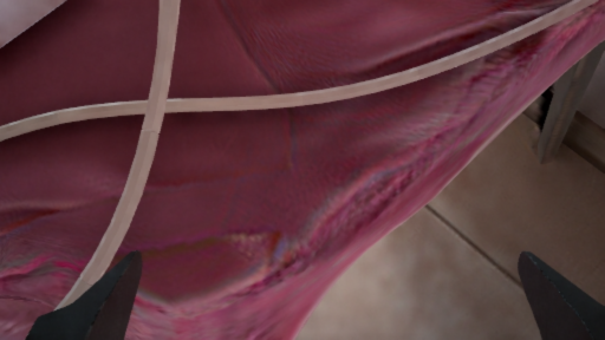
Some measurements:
What is the depth value of point [537, 275], in millimeters? Return JSON. -> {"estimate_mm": 146}
From the camera's point of view, how much farther is the cord at [161, 108] than point [64, 314], in millimeters? Return JSON. -> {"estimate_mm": 80}
Depth estimate for point [117, 229], please. Report lengths in millimeters. Return JSON. -> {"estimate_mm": 198}
What's the camera depth reading for point [287, 98], in millimeters? Return JSON. -> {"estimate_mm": 264}
Is the gap between the camera and point [23, 130] smaller than 100 mm? Return JSON. -> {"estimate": false}
